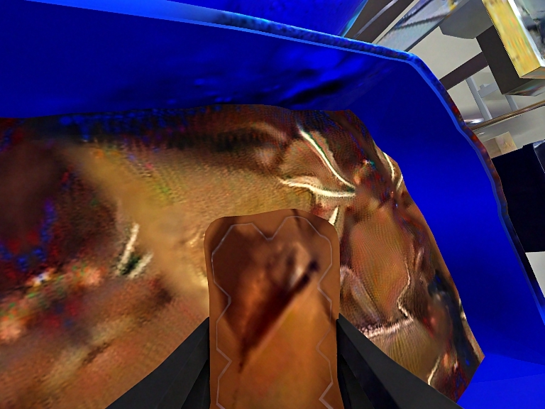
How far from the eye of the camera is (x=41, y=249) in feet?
0.66

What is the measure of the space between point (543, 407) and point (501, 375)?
6.0cm

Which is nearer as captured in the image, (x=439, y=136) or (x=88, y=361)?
(x=88, y=361)

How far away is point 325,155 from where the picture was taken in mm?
376

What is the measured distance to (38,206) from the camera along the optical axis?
0.20m

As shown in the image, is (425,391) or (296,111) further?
(296,111)

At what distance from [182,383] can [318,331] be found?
4.9 cm

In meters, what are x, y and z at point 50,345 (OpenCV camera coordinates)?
(-0.165, 0.105, 0.185)

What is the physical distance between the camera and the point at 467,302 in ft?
1.46

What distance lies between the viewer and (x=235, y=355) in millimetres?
88

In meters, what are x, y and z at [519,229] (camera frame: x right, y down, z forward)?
(0.955, 0.097, 0.958)

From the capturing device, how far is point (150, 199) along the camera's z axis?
9.54 inches

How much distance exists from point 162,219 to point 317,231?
0.658 ft

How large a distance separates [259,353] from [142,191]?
8.09 inches

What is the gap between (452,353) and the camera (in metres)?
0.38

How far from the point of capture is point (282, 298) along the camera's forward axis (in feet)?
0.29
